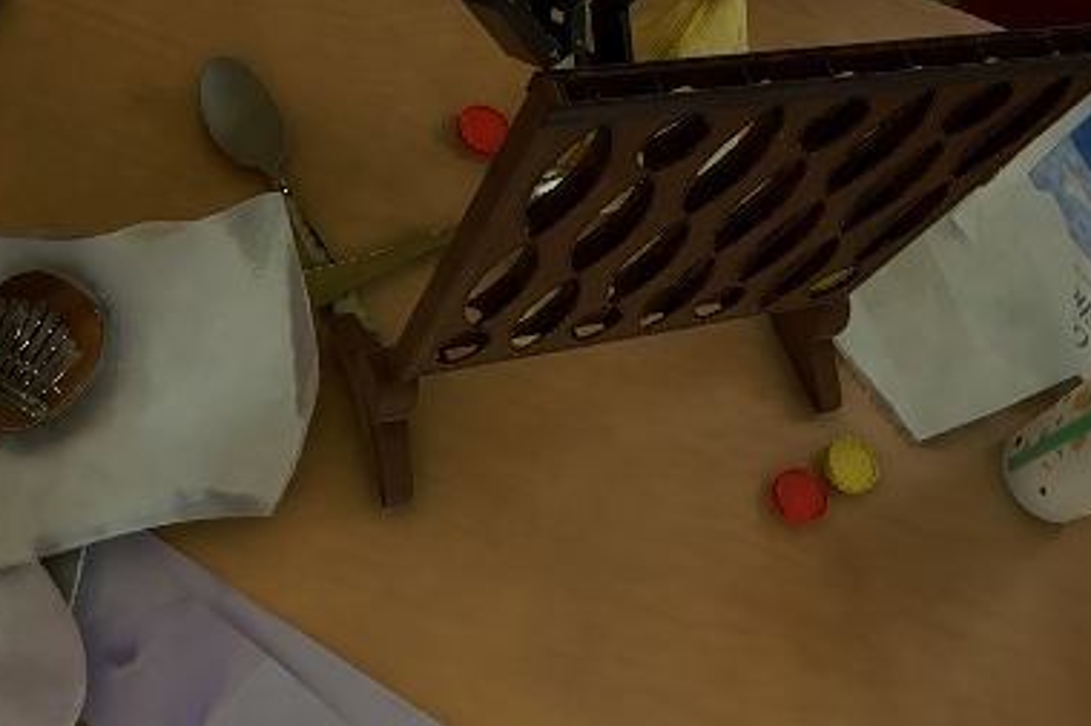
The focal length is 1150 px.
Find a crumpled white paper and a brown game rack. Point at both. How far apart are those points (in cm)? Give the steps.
Crumpled white paper: at (213, 328), depth ≈ 50.3 cm
Brown game rack: at (946, 133), depth ≈ 46.0 cm
Difference across the image ≈ 31.0 cm
Depth difference = 50.3 − 46.0 = 4.3 cm
Distance = √(difference across the image² + depth difference²) = √(31.0² + 4.3²) = 31.3 cm
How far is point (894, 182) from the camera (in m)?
0.514
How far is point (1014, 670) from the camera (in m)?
0.627
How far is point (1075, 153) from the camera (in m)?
0.730
